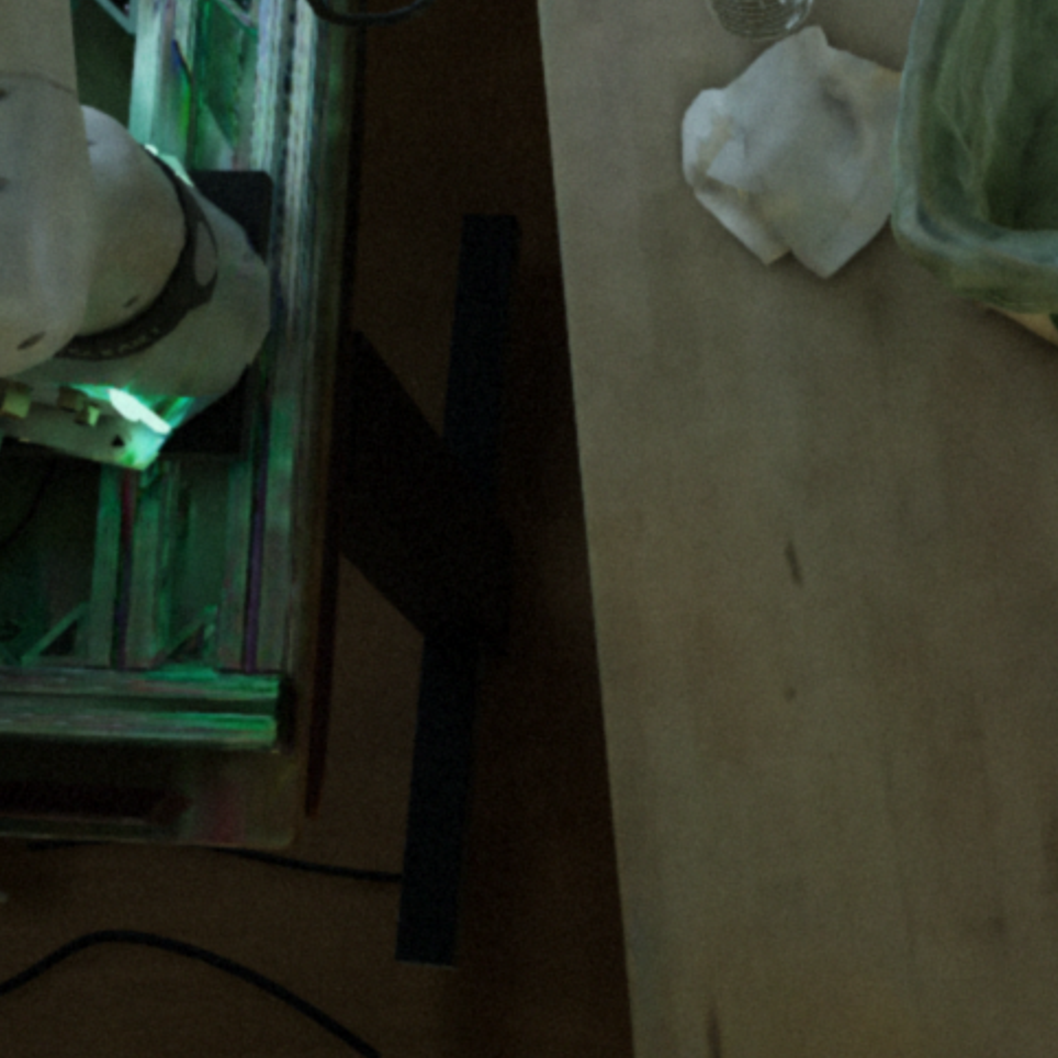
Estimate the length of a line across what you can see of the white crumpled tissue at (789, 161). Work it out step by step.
True span ≈ 11.7 cm
Edge pixels: (727, 228), (879, 66)
Span in the image = √((879 − 727)² + (228 − 66)²) = 222 px
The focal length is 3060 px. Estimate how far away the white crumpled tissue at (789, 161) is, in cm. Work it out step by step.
Distance from the camera = focal length × true span ÷ span in the image = 3060 × 11.7 ÷ 222 = 161.3 cm
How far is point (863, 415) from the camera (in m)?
1.583
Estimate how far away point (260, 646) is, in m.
1.711
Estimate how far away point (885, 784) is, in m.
1.518
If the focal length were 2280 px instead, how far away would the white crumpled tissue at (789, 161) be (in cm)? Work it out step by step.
Distance from the camera = focal length × true span ÷ span in the image = 2280 × 11.7 ÷ 222 = 120.2 cm
